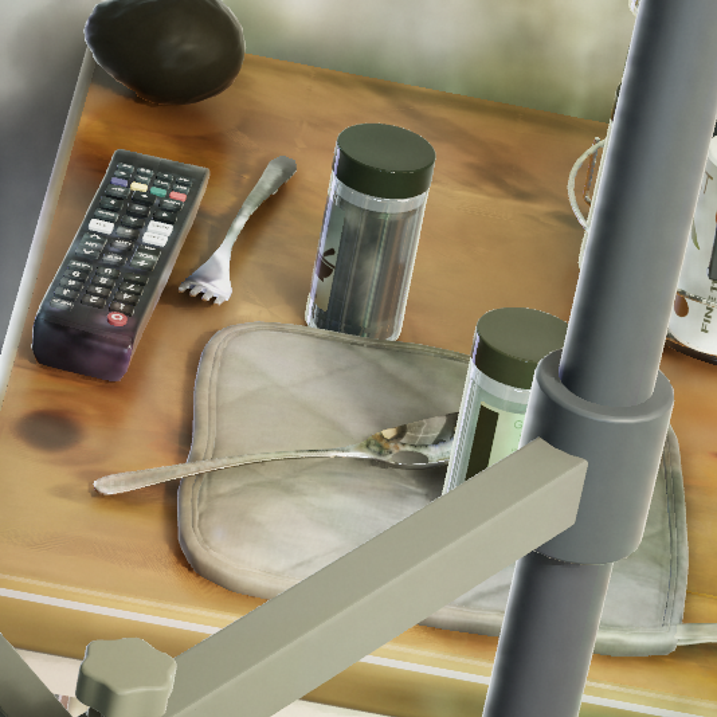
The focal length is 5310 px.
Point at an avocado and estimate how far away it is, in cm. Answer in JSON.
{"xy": [124, 43], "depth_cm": 246.2}
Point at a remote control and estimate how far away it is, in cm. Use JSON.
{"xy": [113, 249], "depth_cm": 231.6}
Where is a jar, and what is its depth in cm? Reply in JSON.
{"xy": [372, 274], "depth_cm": 231.3}
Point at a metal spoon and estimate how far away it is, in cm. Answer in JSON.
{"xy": [438, 428], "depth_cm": 225.6}
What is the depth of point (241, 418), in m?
2.243
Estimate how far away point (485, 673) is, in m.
2.140
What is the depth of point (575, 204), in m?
2.383
